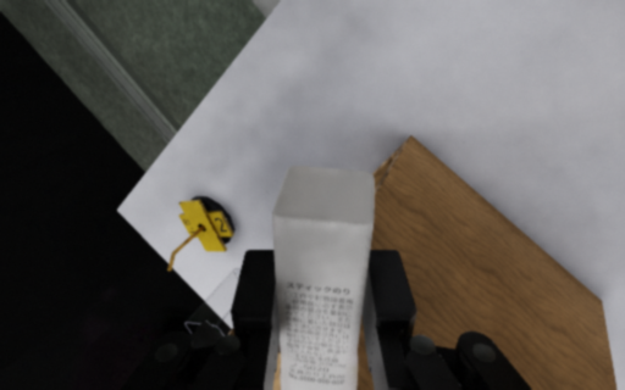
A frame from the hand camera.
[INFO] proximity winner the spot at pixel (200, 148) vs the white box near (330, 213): The white box near (330, 213).
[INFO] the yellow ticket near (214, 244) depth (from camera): 49 cm.
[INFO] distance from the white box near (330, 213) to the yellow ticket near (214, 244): 44 cm.
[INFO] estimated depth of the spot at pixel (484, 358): 6 cm.
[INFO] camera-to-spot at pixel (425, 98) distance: 29 cm.
